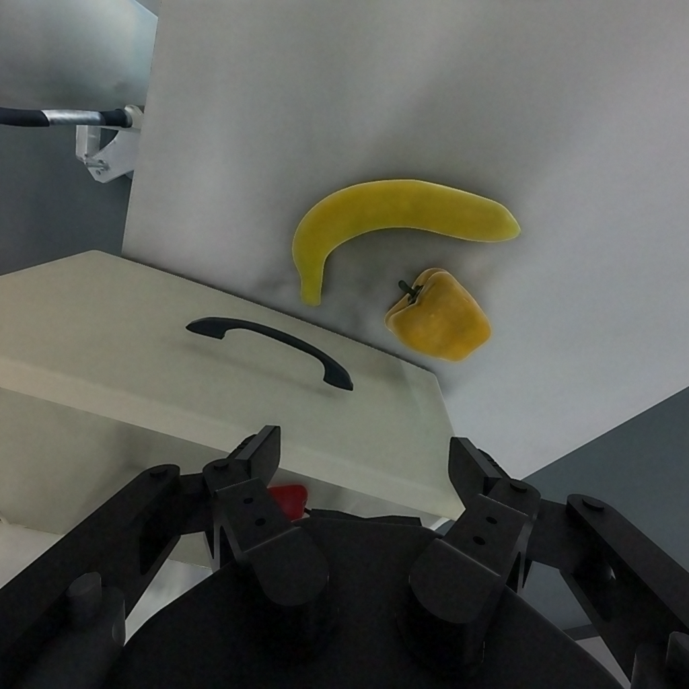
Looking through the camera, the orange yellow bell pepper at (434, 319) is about 8.7 in away.
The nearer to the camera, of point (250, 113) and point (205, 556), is point (250, 113).
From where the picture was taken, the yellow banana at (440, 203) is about 7.8 in away.
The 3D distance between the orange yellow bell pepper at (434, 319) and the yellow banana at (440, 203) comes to 3.4 in.
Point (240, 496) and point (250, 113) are 10.3 in apart.
